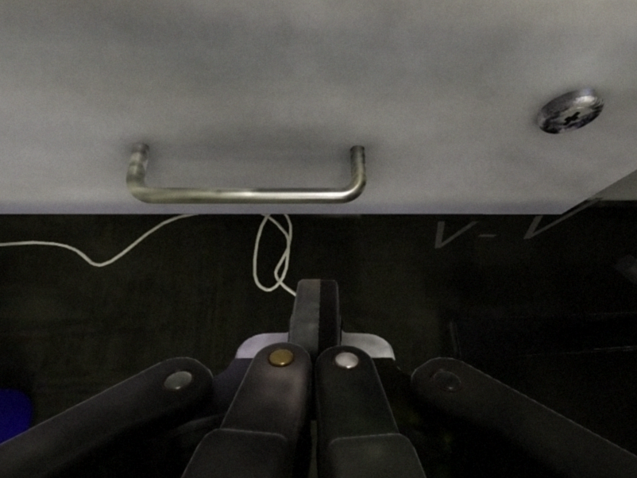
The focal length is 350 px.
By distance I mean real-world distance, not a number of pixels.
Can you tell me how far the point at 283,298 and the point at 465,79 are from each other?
2.548ft

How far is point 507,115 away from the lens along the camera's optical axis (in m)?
0.147

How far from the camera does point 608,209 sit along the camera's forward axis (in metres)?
0.971

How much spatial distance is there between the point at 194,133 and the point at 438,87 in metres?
0.104

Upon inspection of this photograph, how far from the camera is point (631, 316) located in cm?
62.6

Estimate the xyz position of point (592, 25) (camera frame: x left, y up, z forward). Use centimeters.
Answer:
(-8.6, 6.7, 10.7)

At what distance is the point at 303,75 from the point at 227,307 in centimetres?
79.0

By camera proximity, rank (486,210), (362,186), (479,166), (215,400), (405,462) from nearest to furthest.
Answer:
(405,462), (215,400), (362,186), (479,166), (486,210)

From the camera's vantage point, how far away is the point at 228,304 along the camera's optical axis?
85.6cm

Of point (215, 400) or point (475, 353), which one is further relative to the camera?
point (475, 353)

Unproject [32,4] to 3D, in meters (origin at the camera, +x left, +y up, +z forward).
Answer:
(0.081, 0.067, 0.100)

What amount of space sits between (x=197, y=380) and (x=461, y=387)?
4.7 centimetres

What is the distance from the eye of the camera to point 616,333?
657 millimetres

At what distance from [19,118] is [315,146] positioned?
123 millimetres

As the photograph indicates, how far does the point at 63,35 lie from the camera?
0.360 feet

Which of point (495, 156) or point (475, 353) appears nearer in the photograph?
point (495, 156)

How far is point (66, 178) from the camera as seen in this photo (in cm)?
19.1

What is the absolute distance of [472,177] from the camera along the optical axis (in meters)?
0.196

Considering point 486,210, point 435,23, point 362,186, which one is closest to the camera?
point 435,23

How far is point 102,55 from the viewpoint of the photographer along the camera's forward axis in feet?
0.383

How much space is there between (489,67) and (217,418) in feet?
0.444

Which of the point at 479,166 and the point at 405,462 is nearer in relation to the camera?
the point at 405,462

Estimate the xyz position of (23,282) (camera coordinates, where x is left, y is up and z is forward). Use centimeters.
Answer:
(70.5, -10.2, 86.3)
